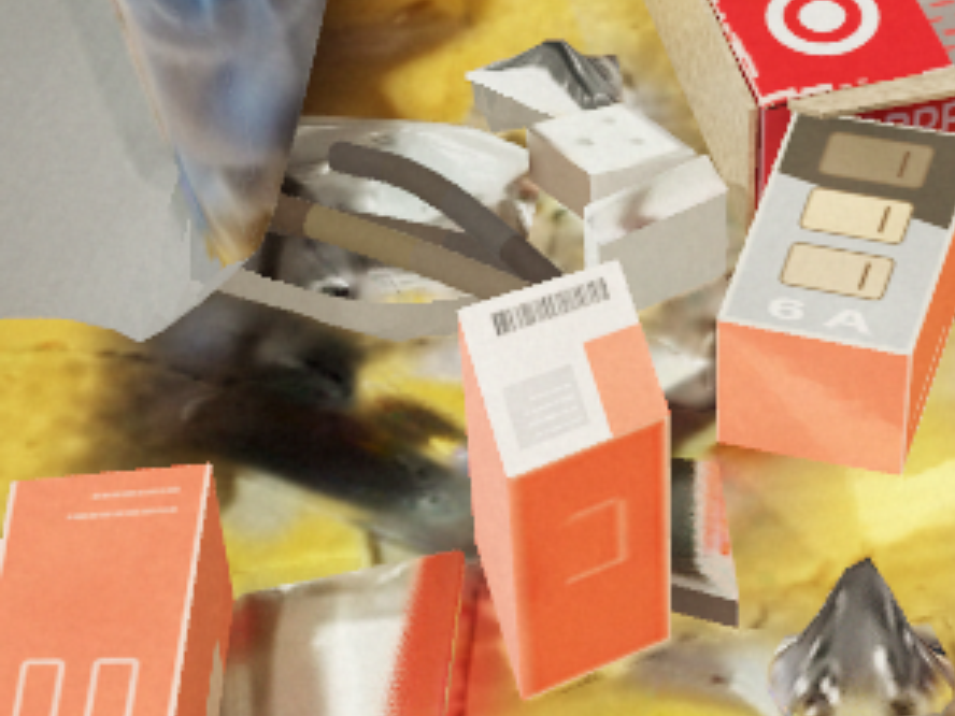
Query: how long is the upright orange box at pixel (543, 533) actually, not in the image
No need to be exact.
Result: About 11 cm.
Query: Find which of the upright orange box at pixel (543, 533) and the white wall socket at pixel (637, 175) lies farther from the camera.
Result: The white wall socket.
